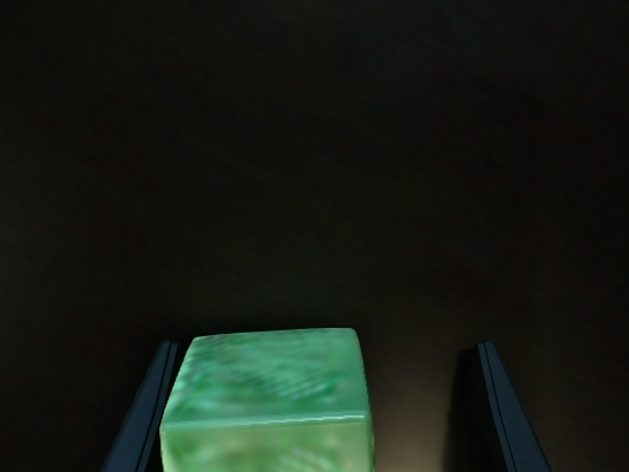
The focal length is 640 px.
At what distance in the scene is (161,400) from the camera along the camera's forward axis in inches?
3.95

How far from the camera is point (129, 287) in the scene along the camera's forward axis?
4.45 inches

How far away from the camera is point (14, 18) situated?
0.329 ft

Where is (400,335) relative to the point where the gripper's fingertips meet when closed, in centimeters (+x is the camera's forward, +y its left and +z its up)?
(0.4, -1.3, 0.4)

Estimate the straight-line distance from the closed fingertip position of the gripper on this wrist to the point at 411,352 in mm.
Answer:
16

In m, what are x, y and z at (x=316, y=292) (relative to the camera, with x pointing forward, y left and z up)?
(0.114, 0.000, -0.010)

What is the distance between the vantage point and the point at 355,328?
11.6 centimetres

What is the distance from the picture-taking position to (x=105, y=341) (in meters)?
0.116

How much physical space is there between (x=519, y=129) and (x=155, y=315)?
0.071 metres

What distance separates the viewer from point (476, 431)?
0.108 m

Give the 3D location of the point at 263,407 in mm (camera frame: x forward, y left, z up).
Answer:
(90, 7, -24)

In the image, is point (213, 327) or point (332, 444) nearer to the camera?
point (332, 444)

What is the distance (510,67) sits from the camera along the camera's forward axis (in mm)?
104

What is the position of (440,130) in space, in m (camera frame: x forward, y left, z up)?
(0.106, -0.021, 0.018)

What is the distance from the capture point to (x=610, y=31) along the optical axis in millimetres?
102

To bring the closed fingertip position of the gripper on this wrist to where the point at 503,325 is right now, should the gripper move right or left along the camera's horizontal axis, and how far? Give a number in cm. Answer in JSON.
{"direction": "right", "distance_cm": 3.2}

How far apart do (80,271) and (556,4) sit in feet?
0.298

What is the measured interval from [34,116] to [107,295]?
0.032m

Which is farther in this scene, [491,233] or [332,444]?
[491,233]

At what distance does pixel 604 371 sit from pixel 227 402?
73 millimetres

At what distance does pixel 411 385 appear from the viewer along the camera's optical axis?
0.120 meters

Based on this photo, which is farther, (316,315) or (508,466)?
(316,315)

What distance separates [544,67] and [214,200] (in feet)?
0.194

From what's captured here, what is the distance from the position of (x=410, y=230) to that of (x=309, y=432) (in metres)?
0.040

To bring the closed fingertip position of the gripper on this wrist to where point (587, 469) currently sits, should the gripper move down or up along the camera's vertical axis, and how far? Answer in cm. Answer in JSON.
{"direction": "down", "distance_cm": 2.5}
